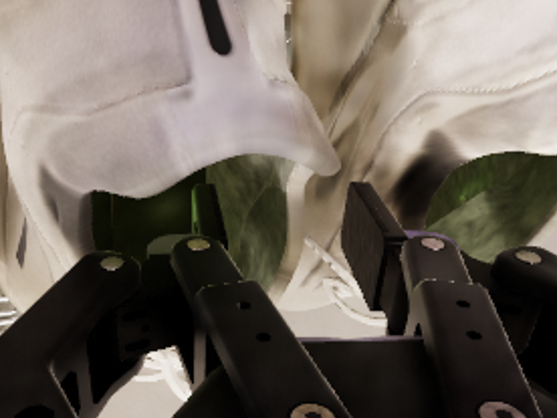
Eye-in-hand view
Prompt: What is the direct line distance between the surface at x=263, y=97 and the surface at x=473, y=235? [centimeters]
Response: 14.4

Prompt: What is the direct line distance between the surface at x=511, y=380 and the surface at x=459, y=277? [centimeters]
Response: 3.5

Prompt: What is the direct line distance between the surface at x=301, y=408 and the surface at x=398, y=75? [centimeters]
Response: 12.6

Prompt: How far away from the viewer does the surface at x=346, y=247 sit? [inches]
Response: 6.8

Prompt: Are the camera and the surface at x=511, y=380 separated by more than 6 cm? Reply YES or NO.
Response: YES

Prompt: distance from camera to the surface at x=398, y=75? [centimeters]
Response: 17.8

